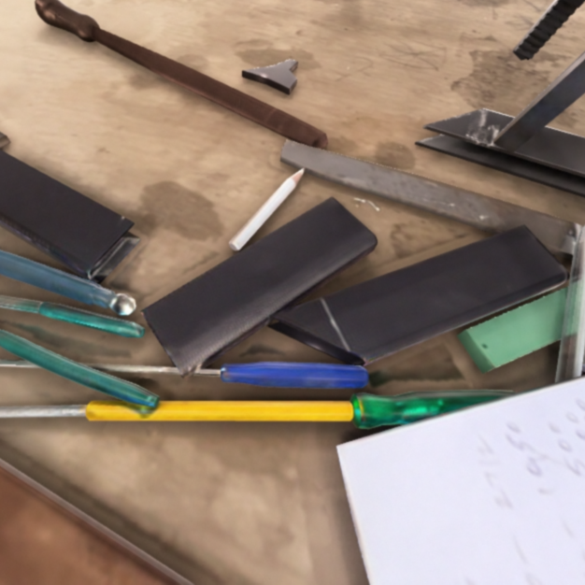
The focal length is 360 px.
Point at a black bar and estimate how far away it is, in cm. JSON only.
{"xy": [92, 238], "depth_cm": 20.0}
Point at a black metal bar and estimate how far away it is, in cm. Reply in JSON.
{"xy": [548, 152], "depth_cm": 24.1}
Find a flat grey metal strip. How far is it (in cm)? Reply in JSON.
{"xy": [463, 200], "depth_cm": 23.4}
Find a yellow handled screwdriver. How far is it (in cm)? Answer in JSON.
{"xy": [387, 409], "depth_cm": 16.1}
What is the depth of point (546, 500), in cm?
13.8
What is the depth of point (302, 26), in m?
0.343
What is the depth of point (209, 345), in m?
0.172
